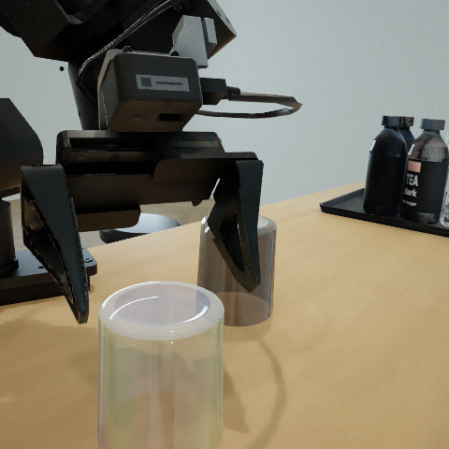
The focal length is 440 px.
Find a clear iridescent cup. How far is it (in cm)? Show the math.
Position in the image: (152, 369)
Edge pixels: (98, 365), (223, 365)
Size in the image = 223 − 98 = 125 px
Physical size ≈ 6.4 cm
Distance = focal length × physical size ÷ size in the image = 440 × 6.4 ÷ 125 = 22.5 cm
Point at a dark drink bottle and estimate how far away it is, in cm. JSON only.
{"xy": [429, 166], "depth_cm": 71.9}
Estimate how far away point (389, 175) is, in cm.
76.0
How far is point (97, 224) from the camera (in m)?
0.291
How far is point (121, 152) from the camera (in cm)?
26.3
